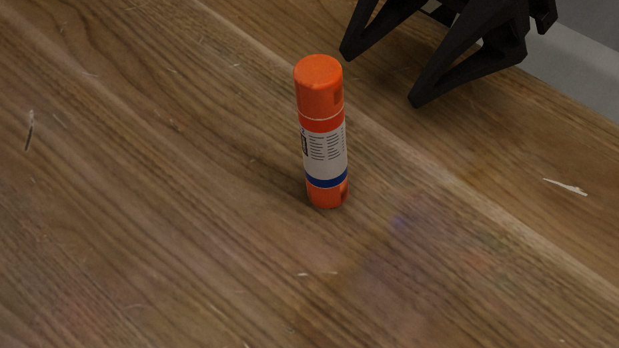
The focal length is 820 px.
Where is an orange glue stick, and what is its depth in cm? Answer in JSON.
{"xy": [325, 181], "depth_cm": 48.2}
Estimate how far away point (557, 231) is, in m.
0.48
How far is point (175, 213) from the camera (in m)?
0.51
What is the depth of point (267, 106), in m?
0.56
